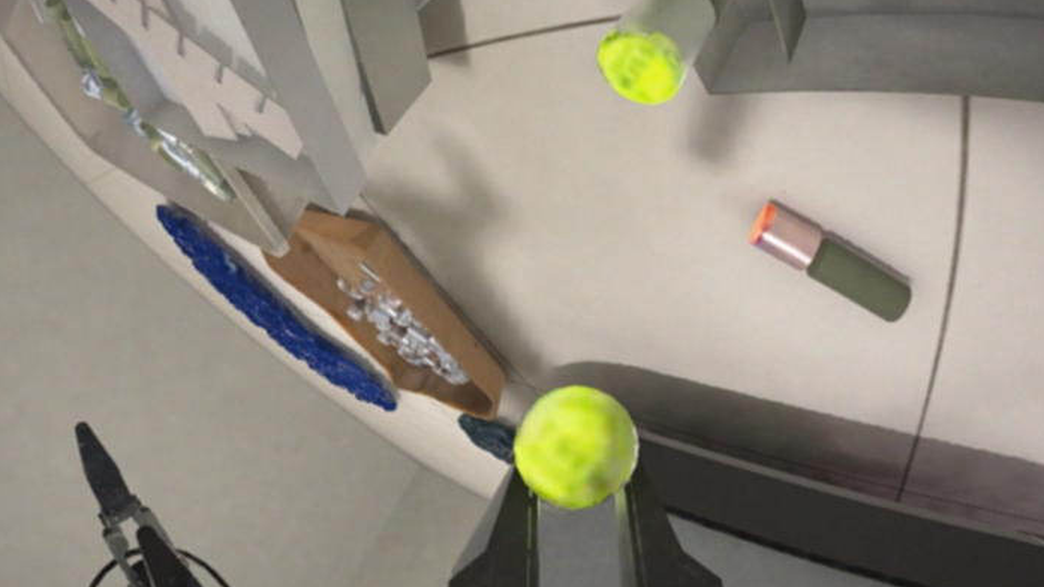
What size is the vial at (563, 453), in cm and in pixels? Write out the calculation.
Real span ≈ 1.9 cm
Edges: (521, 474), (632, 419)
Span in pixels = √((632 − 521)² + (474 − 419)²) = 124 px
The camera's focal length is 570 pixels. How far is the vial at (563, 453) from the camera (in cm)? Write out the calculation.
Distance from the camera = focal length × real span / span in pixels = 570 × 1.9 / 124 = 8.7 cm
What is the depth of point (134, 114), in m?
0.334
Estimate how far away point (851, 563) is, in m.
0.283
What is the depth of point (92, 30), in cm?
18.4
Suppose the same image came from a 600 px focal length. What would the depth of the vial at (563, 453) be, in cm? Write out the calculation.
Distance from the camera = focal length × real span / span in pixels = 600 × 1.9 / 124 = 9.2 cm
